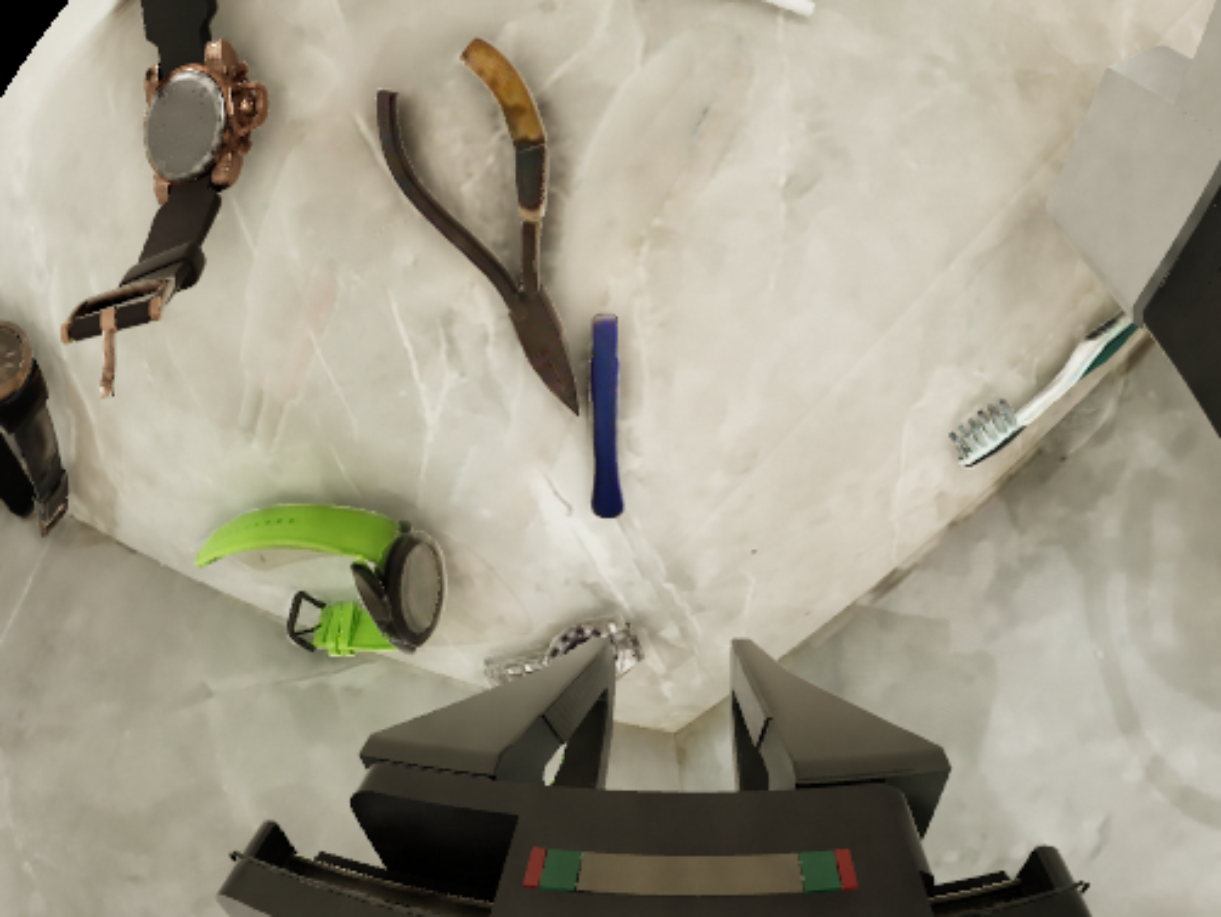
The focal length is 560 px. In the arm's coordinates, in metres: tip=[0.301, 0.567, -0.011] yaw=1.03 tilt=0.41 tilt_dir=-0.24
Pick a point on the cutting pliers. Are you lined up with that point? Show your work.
Cutting pliers: pixel (543, 322)
Where the gripper would land: (648, 451)
Error right in the picture ≈ -0.029 m
Error up in the picture ≈ 0.058 m
Picture right, in the arm's axes = (cos(yaw), sin(yaw)) = (cos(1.03), sin(1.03)) = (0.515, 0.857)
Picture up, in the arm's axes = (-sin(yaw), cos(yaw)) = (-0.857, 0.515)
Move = error right · picture right + error up · picture up = -0.029 · (0.515, 0.857) + 0.058 · (-0.857, 0.515) = (-0.065, 0.005) m
Goal = tip + move = (0.301, 0.567) + (-0.065, 0.005) = (0.236, 0.572) m
Length of the move = √((-0.065)² + 0.005²) = 0.065 m
Lined up (within 0.02 m)? 0.065 ≥ 0.02, so no
